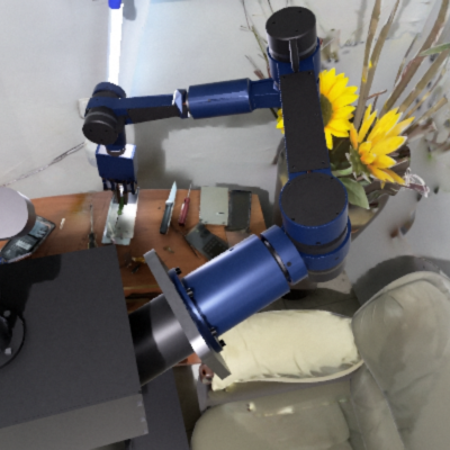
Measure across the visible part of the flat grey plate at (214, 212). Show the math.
Real span ≈ 7.3 cm
Opposite edges: (200, 205), (228, 206)
Span in pixels = √((228 − 200)² + (206 − 205)²) = 28 px
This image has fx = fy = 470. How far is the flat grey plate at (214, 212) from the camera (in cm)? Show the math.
Depth = focal length × real span ÷ span in pixels = 470 × 7.3 ÷ 28 = 122.5 cm
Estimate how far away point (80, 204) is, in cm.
120.6
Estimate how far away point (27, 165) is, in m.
1.384
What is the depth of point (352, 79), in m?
1.443
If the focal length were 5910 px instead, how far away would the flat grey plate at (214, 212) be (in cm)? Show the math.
Depth = focal length × real span ÷ span in pixels = 5910 × 7.3 ÷ 28 = 1540.8 cm
